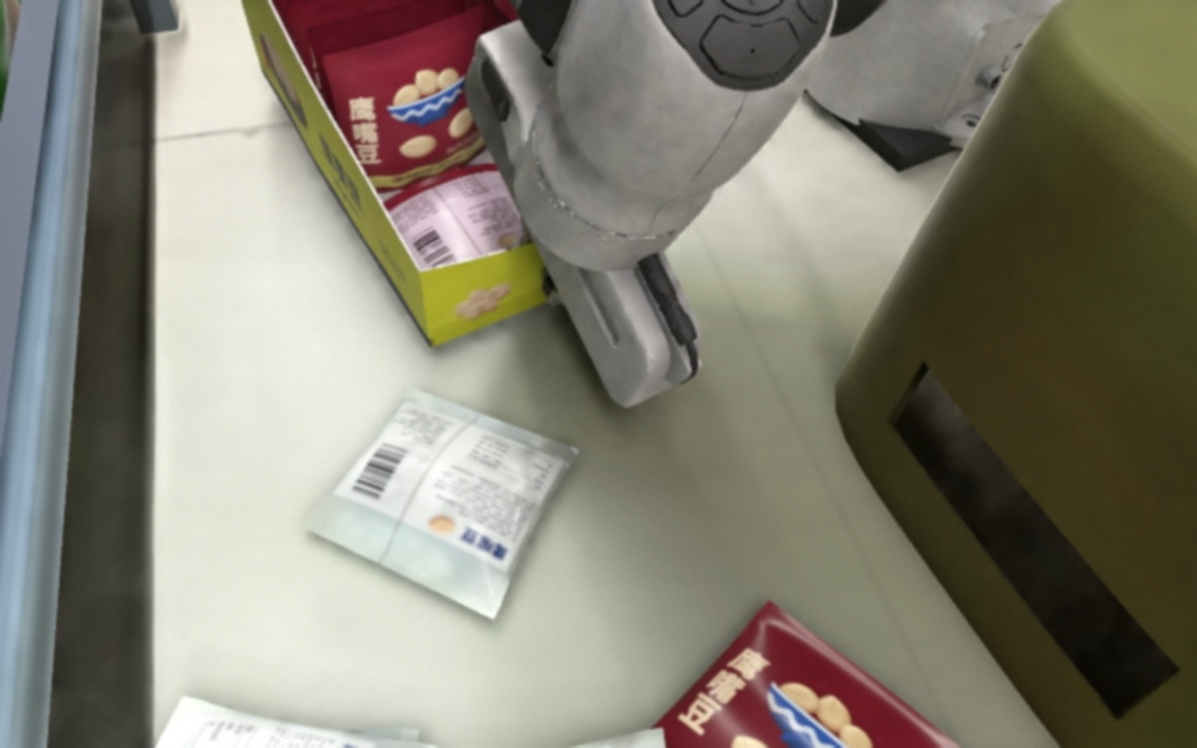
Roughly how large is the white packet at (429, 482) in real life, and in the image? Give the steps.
Physical size ~ 10.4 cm
Endpoints: (363, 450), (531, 532)
Size in the image = sqrt((531 - 363)**2 + (532 - 450)**2) = 187 px
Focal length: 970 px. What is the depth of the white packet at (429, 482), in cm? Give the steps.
Distance = focal length * physical size / size in the image = 970 * 10.4 / 187 = 53.9 cm
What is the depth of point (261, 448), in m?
0.54
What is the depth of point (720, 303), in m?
0.62
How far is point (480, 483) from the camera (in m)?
0.51
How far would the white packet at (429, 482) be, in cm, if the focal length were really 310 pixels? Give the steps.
Distance = focal length * physical size / size in the image = 310 * 10.4 / 187 = 17.2 cm
